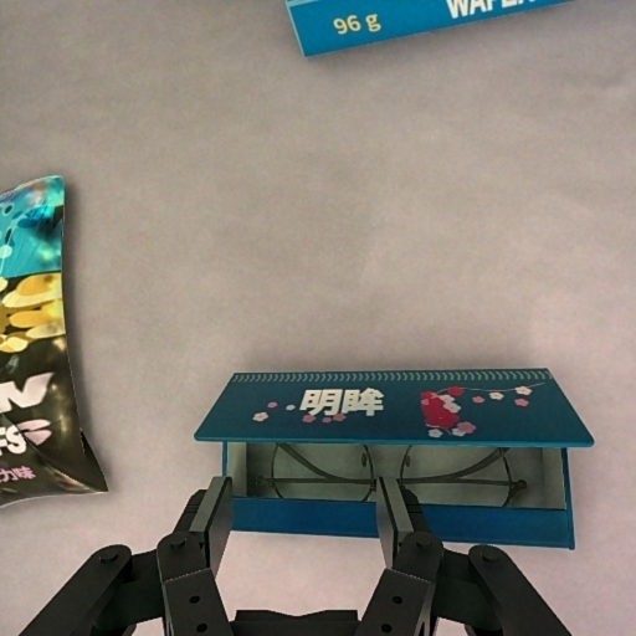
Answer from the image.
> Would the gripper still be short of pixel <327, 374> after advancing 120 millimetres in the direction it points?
No
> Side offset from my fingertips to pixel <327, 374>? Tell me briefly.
Around 10 millimetres right.
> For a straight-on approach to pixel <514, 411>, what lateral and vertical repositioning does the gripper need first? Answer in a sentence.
You'd go 86 millimetres right and 34 millimetres up.
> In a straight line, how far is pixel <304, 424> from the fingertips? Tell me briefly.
Close to 30 millimetres.
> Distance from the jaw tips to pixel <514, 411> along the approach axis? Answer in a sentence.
It's 9 millimetres.
